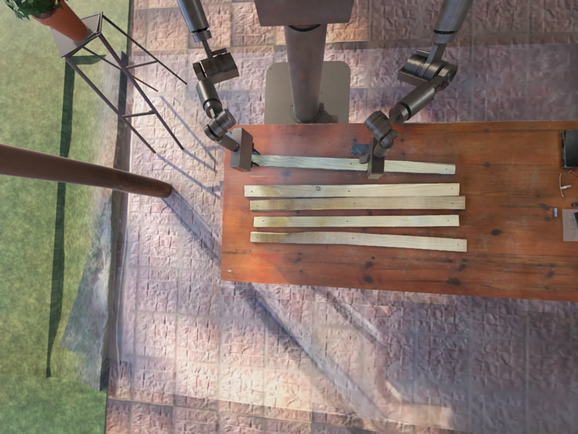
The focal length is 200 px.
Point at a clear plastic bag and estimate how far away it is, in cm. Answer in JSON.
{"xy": [569, 229], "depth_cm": 81.4}
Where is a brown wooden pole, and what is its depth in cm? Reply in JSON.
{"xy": [96, 174], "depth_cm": 114.3}
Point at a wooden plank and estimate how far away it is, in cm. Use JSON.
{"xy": [336, 164], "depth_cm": 88.9}
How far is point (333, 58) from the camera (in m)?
1.674
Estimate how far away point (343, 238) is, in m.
0.885
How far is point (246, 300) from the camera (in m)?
1.694
